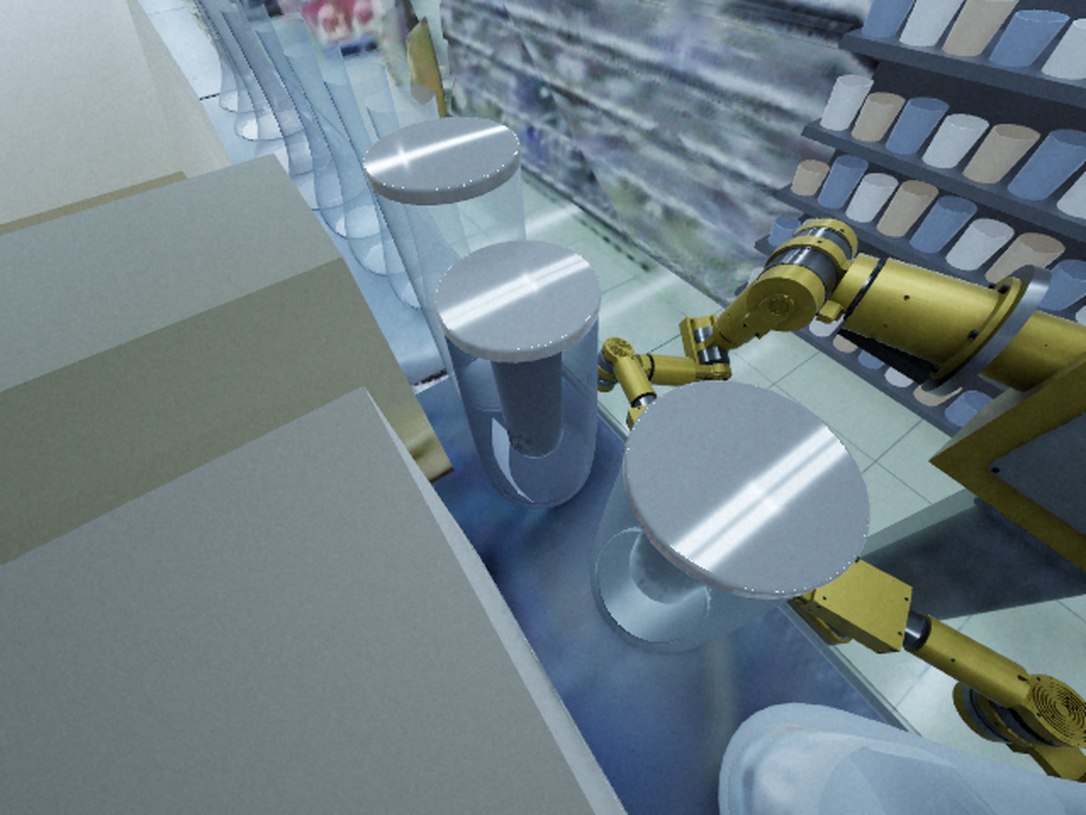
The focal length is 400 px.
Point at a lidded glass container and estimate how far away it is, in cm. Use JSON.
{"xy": [735, 549], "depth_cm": 14.0}
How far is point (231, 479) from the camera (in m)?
0.132
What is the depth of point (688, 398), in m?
0.177
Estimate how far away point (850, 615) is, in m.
0.475
